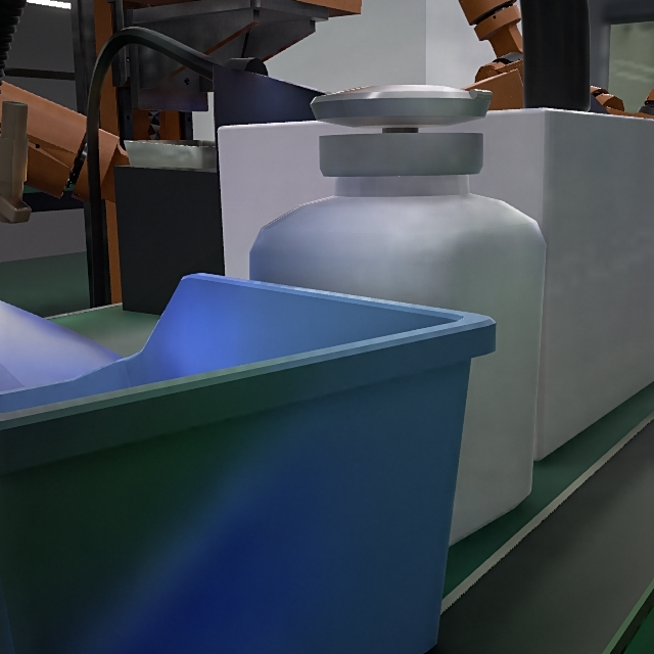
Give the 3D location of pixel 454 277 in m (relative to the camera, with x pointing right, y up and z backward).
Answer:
(0.028, 0.011, -0.201)

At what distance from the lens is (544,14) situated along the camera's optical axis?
0.336m

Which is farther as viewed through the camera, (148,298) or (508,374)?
(148,298)

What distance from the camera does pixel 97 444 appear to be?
0.115 meters

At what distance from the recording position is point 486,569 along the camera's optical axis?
0.687 ft

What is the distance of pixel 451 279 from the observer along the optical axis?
0.656 feet

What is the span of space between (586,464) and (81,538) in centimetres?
19.4

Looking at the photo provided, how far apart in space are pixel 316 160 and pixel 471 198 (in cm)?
10.9

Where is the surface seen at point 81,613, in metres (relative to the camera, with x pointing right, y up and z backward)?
(-0.033, -0.038, -0.122)

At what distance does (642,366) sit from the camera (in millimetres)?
354

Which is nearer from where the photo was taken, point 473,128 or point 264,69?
point 473,128

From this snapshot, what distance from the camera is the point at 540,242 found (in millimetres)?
228

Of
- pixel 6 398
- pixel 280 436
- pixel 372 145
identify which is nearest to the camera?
pixel 280 436

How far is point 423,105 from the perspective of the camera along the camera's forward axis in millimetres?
207

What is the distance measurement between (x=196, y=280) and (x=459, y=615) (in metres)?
0.104

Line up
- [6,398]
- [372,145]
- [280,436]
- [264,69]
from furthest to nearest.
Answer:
[264,69] → [6,398] → [372,145] → [280,436]

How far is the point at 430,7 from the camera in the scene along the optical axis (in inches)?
106.14

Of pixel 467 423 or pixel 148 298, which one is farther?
pixel 148 298

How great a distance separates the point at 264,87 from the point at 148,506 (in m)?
0.368

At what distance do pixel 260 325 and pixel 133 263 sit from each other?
0.355 metres

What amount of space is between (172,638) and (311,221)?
0.111 meters

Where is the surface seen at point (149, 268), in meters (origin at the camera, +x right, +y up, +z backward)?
(-0.105, 0.035, -0.546)

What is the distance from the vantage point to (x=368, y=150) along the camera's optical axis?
0.211m
